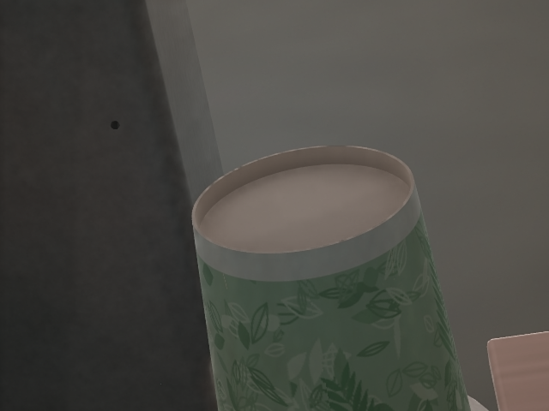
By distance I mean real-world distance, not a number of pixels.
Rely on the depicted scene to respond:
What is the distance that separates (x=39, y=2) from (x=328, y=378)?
0.303 meters

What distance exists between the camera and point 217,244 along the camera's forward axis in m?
0.360

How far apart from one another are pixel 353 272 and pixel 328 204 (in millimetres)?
32

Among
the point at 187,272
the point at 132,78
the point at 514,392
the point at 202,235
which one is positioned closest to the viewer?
the point at 202,235

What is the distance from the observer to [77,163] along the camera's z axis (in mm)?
646

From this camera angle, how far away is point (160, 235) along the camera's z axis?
2.176ft

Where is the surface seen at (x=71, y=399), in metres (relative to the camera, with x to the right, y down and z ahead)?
(-0.100, 0.095, 0.705)

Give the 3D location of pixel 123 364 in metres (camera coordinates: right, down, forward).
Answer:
(-0.073, 0.077, 0.696)

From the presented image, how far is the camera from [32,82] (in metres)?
0.628

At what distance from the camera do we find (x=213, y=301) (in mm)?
372

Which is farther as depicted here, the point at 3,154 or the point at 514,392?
the point at 514,392

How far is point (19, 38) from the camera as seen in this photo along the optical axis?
24.34 inches

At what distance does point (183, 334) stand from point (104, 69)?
14.0 cm

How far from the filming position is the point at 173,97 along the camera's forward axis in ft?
2.161

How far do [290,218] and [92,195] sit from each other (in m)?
0.290

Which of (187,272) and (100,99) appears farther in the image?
(187,272)

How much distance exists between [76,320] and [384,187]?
0.331 metres

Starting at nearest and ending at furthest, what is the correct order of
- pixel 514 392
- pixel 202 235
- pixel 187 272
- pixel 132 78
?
pixel 202 235
pixel 132 78
pixel 187 272
pixel 514 392

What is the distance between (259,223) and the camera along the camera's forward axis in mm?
378

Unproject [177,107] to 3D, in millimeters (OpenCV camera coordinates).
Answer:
(-45, -46, 668)

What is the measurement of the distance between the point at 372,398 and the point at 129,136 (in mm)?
299

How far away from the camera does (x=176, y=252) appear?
66.7cm

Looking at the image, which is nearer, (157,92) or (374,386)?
(374,386)
